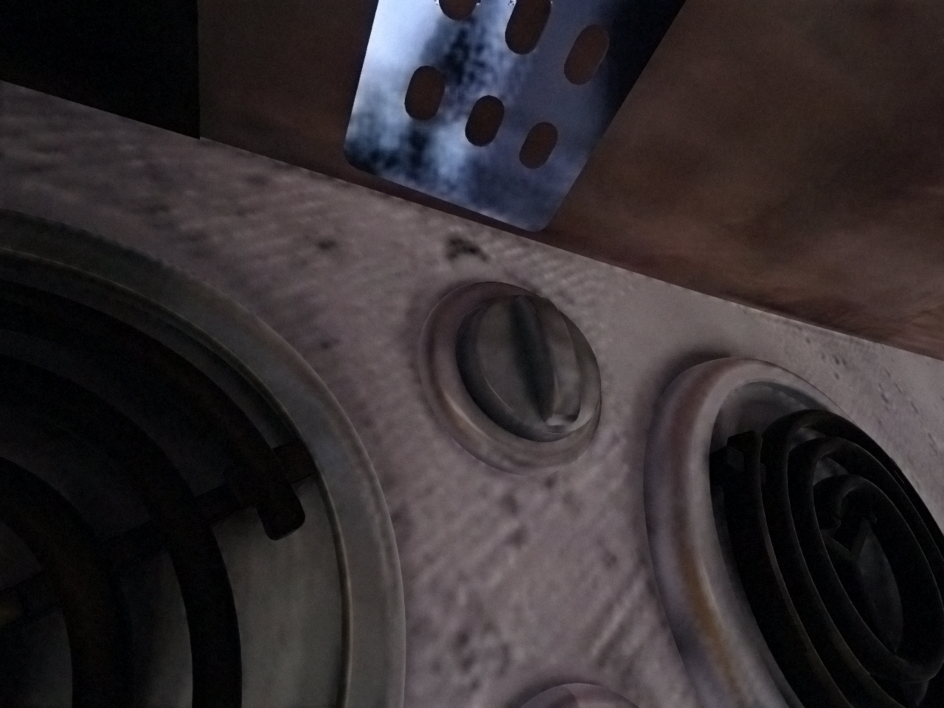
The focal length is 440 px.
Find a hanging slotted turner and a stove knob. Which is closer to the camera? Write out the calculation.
Hanging slotted turner: pixel (394, 142), depth ≈ 5.3 cm
Stove knob: pixel (562, 380), depth ≈ 9.9 cm
Compare the depths: 5.3 < 9.9
Closer: hanging slotted turner
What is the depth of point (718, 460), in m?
0.123
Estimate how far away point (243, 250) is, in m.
0.097
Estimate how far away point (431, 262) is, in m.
0.121
